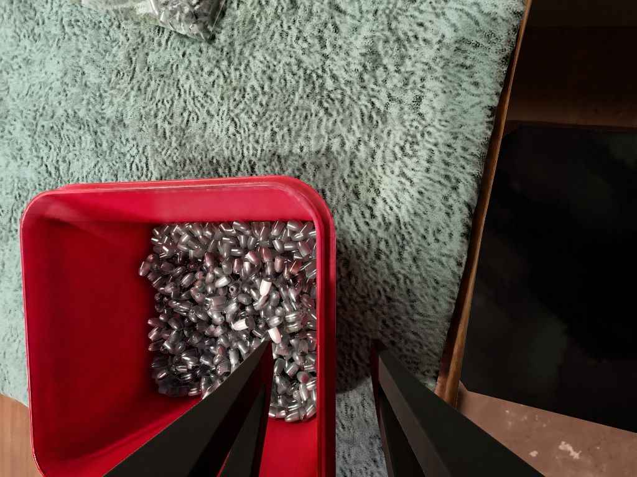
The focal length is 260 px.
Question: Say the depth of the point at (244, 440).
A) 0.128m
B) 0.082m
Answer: B)

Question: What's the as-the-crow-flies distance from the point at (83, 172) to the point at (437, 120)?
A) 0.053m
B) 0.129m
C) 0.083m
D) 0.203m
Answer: D)

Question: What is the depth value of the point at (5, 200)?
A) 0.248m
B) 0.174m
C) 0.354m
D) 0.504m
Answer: B)

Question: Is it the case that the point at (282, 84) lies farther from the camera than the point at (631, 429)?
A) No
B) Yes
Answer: A)

